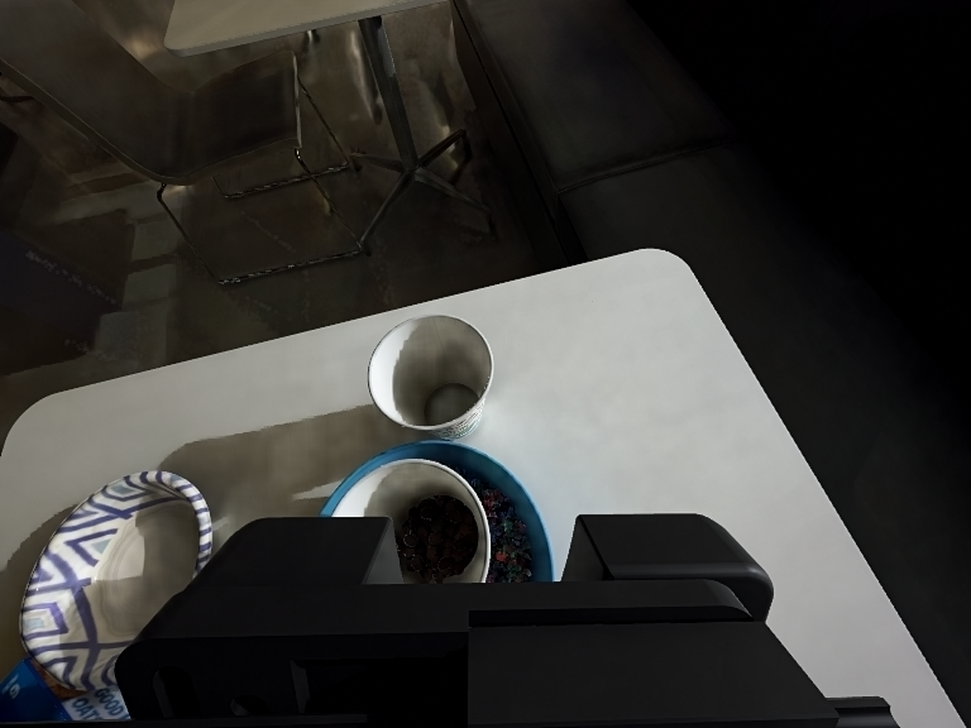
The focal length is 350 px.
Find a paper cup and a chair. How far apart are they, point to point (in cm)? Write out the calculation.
Paper cup: pixel (441, 354), depth: about 31.2 cm
Chair: pixel (46, 61), depth: about 86.6 cm
Difference across the image: about 126.9 cm
Depth difference = 86.6 - 31.2 = 55.4 cm
Straight-line distance = sqrt(difference across the image^2 + depth difference^2) = sqrt(126.9^2 + 55.4^2) = 138.5 cm
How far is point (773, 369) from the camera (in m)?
0.608
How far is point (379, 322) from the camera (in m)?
0.401
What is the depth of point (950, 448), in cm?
53.8
